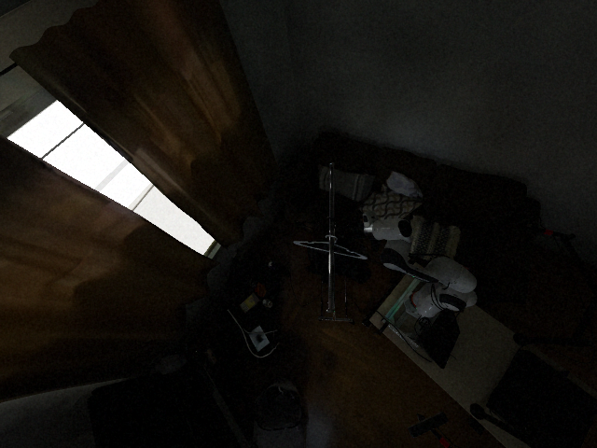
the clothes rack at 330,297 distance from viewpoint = 0.89m
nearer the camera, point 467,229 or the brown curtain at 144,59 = The brown curtain at 144,59
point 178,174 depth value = 1.23m
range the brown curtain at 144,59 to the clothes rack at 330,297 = 1.28m
